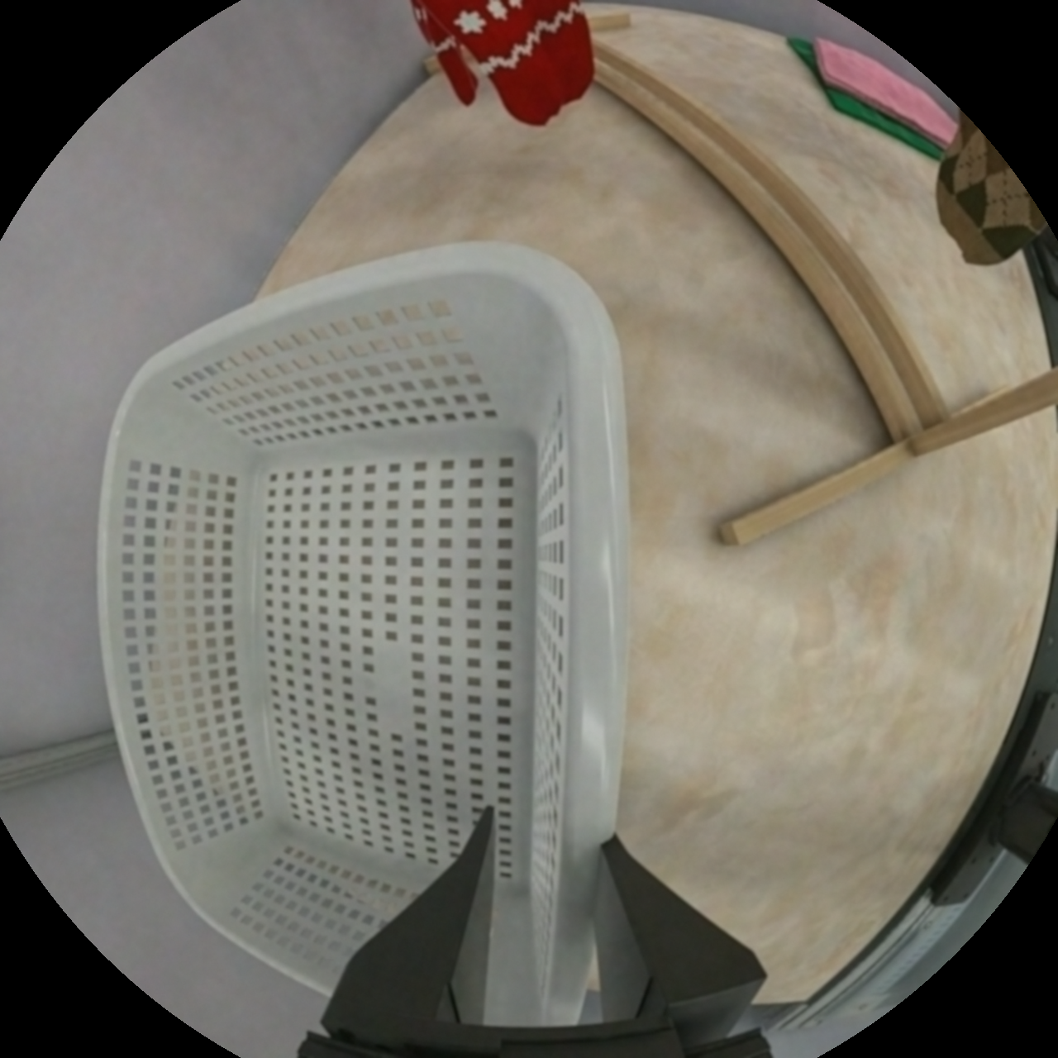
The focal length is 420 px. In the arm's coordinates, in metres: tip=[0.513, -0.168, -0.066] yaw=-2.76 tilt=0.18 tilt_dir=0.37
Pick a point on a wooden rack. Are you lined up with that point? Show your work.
Wooden rack: at (871, 368)
Where the gripper would land: (548, 794)
Error right in the picture ≈ 0.178 m
Error up in the picture ≈ 0.187 m
Picture right, in the arm's axes = (cos(yaw), sin(yaw)) = (cos(-2.76), sin(-2.76)) = (-0.928, -0.372)
Picture up, in the arm's axes = (-sin(yaw), cos(yaw)) = (0.372, -0.928)
Move = error right × picture right + error up × picture up = 0.178 × (-0.928, -0.372) + 0.187 × (0.372, -0.928) = (-0.096, -0.240) m
Goal = tip + move = (0.513, -0.168) + (-0.096, -0.240) = (0.417, -0.408) m
Length of the move = √((-0.096)² + (-0.240)²) = 0.258 m
Lined up (within 0.02 m)? 0.258 ≥ 0.02, so no
